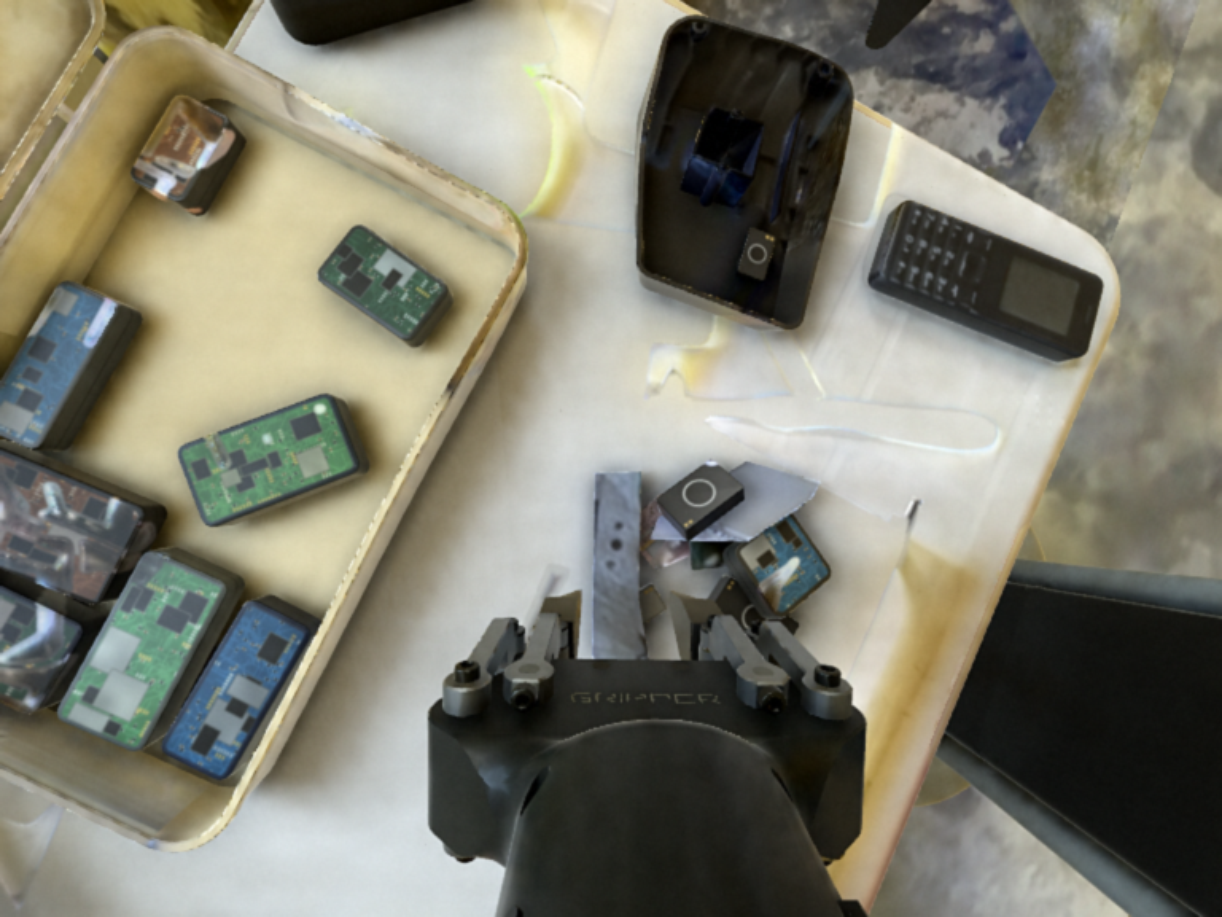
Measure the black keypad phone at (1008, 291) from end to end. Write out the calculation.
True span ≈ 12.2 cm
Edge pixels: (879, 240), (1094, 326)
Apparent span = √((1094 - 879)² + (326 - 240)²) = 232 px
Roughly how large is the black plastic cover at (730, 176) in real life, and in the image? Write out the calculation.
True span ≈ 13.6 cm
Edge pixels: (696, 308), (768, 35)
Apparent span = √((768 - 696)² + (308 - 35)²) = 282 px
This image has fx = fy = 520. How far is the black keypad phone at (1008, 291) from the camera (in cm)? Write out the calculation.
Depth = focal length × true span / apparent span = 520 × 12.2 / 232 = 27.3 cm
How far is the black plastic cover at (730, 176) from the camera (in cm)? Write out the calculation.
Depth = focal length × true span / apparent span = 520 × 13.6 / 282 = 25.1 cm
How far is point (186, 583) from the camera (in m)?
0.229
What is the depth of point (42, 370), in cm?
22.9
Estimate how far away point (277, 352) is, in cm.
25.2
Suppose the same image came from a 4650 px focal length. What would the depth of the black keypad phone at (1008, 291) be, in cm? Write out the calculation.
Depth = focal length × true span / apparent span = 4650 × 12.2 / 232 = 244.5 cm
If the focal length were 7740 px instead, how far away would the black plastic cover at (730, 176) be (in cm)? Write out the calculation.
Depth = focal length × true span / apparent span = 7740 × 13.6 / 282 = 373.3 cm
